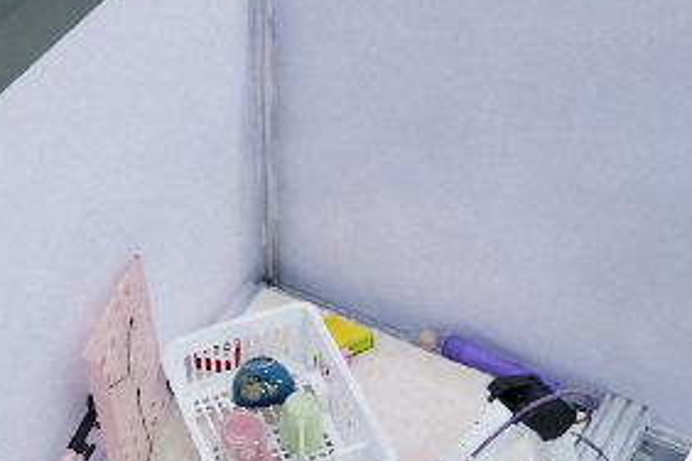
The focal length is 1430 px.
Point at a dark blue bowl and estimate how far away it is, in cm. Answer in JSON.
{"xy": [271, 378], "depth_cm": 266.0}
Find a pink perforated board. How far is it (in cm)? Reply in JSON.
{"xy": [116, 425], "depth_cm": 242.2}
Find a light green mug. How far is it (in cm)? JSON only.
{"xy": [295, 432], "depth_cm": 260.7}
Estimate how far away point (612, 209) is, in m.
2.420
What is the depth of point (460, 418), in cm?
271.0
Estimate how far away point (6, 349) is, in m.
2.249
